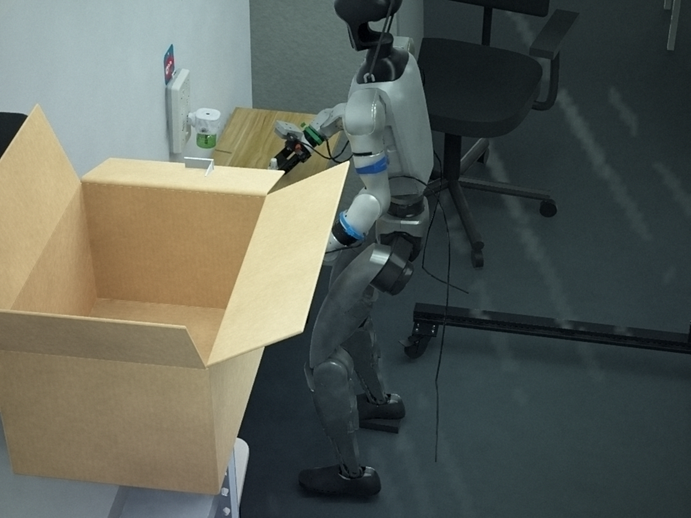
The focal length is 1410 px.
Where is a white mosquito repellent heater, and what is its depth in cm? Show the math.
Position in the image: (205, 124)
Opposite edges: (187, 120), (219, 122)
Span in pixels = √((219 - 187)² + (122 - 120)²) = 32 px
True span ≈ 7.3 cm
Depth = focal length × true span / span in pixels = 1410 × 7.3 / 32 = 321.7 cm
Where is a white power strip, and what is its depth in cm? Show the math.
Position in the image: (182, 82)
Opposite edges: (178, 68), (180, 153)
Span in pixels = √((180 - 178)² + (153 - 68)²) = 85 px
True span ≈ 19.0 cm
Depth = focal length × true span / span in pixels = 1410 × 19.0 / 85 = 315.2 cm
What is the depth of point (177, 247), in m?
1.635
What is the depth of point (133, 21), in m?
2.811
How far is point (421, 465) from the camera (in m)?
3.590
